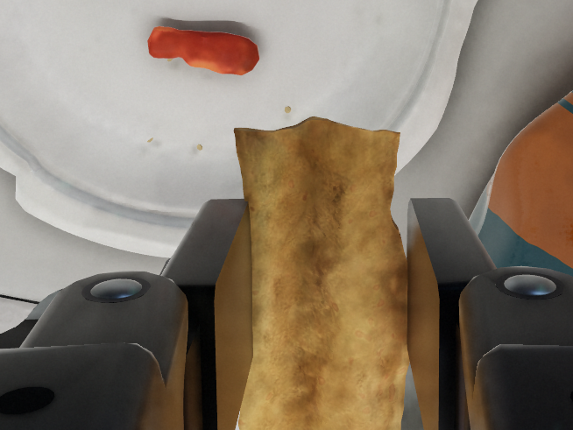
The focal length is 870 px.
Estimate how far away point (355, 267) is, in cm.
11.8
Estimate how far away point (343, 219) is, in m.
0.117
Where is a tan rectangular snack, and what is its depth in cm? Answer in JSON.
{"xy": [304, 391], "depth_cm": 12.5}
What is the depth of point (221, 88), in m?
0.237
